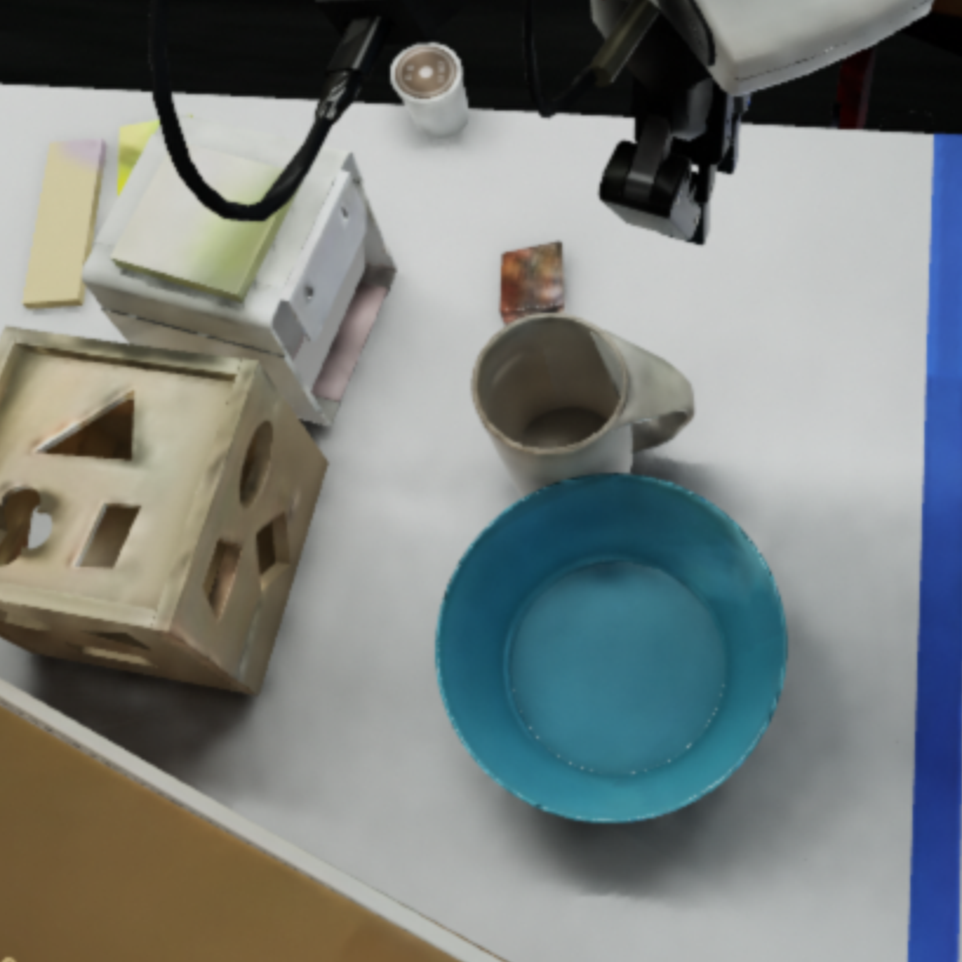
[INFO] direct distance the mug located at column 570, row 393–the wooden shape sorter located at column 74, row 488: 0.28 m
[INFO] the wooden shape sorter located at column 74, row 488 vs the mug located at column 570, row 393 closest: the wooden shape sorter
[INFO] real width of the blue bowl located at column 647, row 596: 0.18 m
